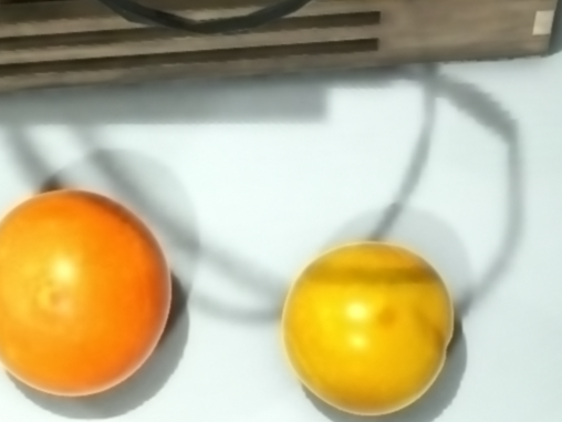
(1) Report the depth value at the yellow round fruit at pixel (373, 315). [cm]
Solution: 77.5 cm
(2) Give the depth of the orange fruit toy at pixel (56, 282) relative to the camera. [cm]
Solution: 77.0 cm
(3) Tell me the distance from the camera to the spot at (258, 257). [cm]
Solution: 84.6 cm
(4) The spot at (178, 34) is how far from the camera (cm)?
Solution: 84.9 cm
(5) The spot at (83, 217): more than 32 cm from the lens or not? (yes/no)
Solution: yes
(6) What's the camera's distance to the spot at (246, 32) (cm)?
Solution: 84.9 cm
(7) how far away is the spot at (71, 43) from the camera in this shot
[cm]
Solution: 84.8 cm
(8) Depth reading at the spot at (42, 290) (cm)?
Solution: 77.1 cm
